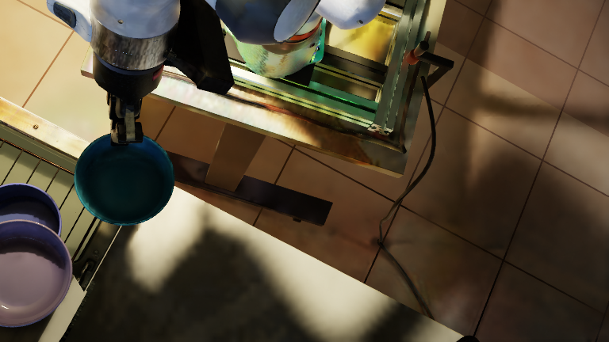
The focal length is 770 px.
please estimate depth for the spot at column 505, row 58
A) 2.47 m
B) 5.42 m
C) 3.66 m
A
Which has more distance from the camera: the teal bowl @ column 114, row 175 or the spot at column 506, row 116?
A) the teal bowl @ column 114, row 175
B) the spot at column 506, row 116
B
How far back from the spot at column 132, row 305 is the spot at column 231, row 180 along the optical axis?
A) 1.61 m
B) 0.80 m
B
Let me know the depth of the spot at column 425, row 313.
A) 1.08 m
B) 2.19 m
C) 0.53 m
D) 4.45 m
B
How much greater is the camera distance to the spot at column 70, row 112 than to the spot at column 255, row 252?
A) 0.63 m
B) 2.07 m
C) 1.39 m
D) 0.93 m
D
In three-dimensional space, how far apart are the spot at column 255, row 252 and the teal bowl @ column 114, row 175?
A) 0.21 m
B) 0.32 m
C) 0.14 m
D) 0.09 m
B
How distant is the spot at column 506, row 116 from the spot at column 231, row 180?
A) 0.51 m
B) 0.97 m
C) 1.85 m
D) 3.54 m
B
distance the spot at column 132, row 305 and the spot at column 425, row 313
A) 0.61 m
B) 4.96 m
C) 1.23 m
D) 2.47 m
C
